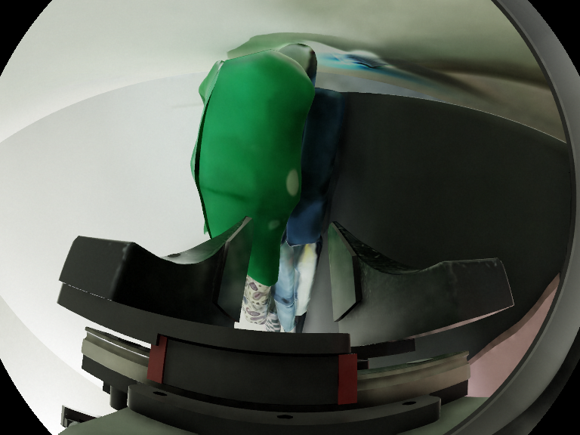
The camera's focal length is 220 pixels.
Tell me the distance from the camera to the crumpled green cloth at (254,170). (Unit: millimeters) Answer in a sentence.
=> The crumpled green cloth at (254,170) is at a depth of 142 mm.
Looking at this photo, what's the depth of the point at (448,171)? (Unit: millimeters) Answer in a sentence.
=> In this image, the depth of the point at (448,171) is roughly 85 mm.
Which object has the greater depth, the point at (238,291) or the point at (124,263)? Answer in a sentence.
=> For the point at (238,291) versus the point at (124,263), the deeper object is the point at (238,291).
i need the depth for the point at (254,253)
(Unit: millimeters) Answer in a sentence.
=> Measured from the camera, the point at (254,253) is 166 mm away.
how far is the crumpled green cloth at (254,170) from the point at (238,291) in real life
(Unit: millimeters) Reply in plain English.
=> Straight-line distance, the point at (238,291) to the crumpled green cloth at (254,170): 76 mm.
